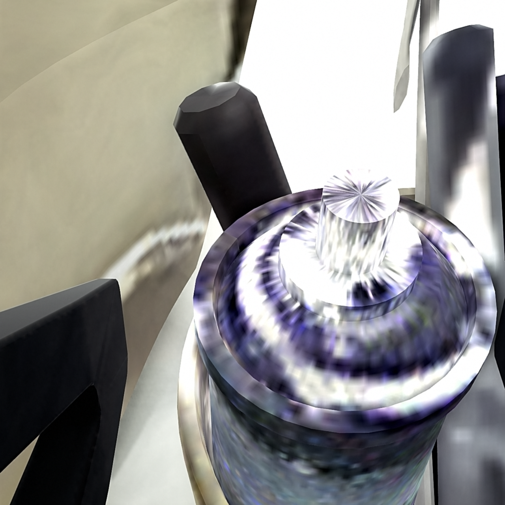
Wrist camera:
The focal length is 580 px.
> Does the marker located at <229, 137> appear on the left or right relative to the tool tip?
left
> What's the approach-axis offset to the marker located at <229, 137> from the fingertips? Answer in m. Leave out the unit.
0.017
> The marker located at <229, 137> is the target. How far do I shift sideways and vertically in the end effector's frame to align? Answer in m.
0.011 left, then 0.019 up
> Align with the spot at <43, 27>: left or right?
left
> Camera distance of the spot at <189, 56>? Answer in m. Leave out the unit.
0.148
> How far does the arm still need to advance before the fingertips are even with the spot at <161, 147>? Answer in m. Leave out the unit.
0.085
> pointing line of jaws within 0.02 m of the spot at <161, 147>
no
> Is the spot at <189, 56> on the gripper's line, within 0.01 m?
no
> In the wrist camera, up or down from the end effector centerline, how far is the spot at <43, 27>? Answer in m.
0.028 up
